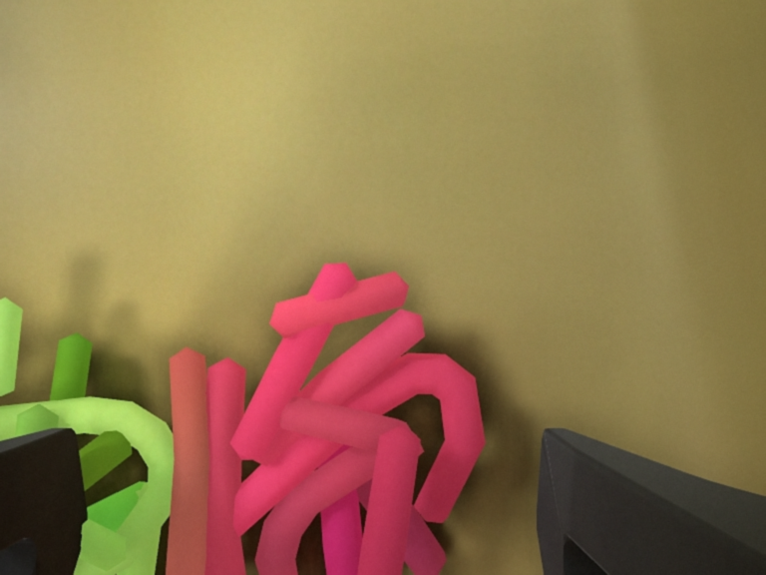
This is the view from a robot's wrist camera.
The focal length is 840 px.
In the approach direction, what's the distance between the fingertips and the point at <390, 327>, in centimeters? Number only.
0.6
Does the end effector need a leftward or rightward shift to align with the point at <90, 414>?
left
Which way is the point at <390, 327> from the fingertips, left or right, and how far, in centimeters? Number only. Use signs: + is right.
1.0
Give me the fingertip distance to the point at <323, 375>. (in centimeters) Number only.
1.2
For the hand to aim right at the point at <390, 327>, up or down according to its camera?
up
